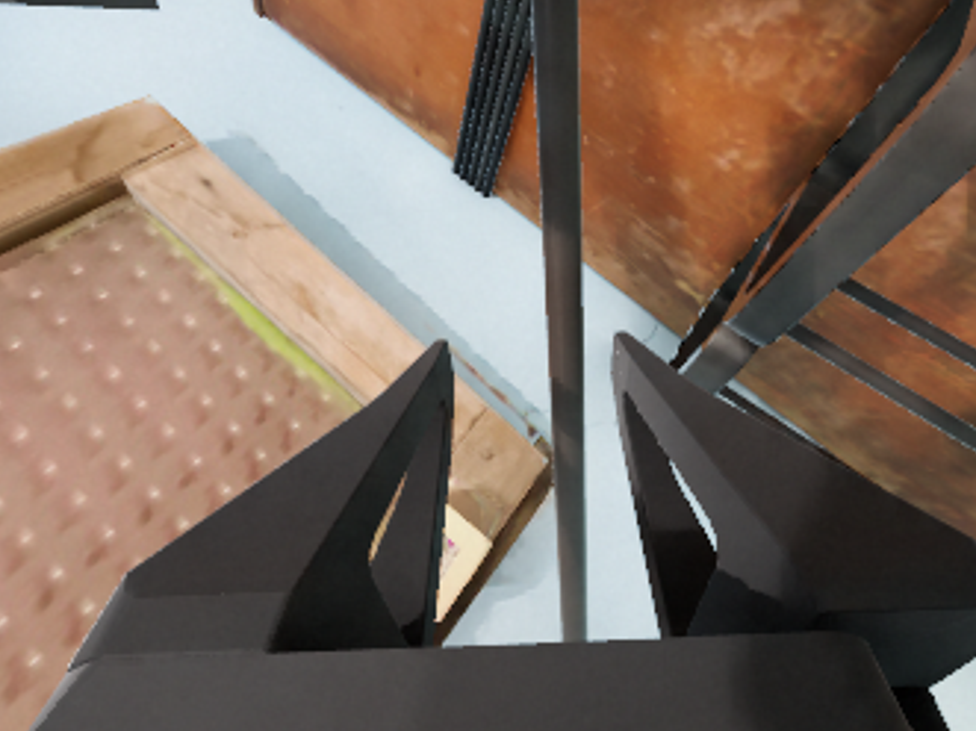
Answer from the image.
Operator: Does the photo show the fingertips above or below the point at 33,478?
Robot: above
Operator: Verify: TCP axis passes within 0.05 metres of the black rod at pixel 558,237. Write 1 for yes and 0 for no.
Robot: 1
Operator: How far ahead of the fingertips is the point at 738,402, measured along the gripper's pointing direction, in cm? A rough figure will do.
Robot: about 19 centimetres
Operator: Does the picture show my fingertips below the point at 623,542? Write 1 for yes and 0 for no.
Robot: 0
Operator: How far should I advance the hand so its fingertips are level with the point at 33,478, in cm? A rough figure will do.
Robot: about 10 centimetres
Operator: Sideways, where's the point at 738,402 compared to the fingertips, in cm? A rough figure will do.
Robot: 19 centimetres to the right
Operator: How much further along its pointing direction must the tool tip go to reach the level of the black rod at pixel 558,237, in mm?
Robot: about 13 millimetres
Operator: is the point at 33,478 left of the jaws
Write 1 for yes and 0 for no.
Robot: 1
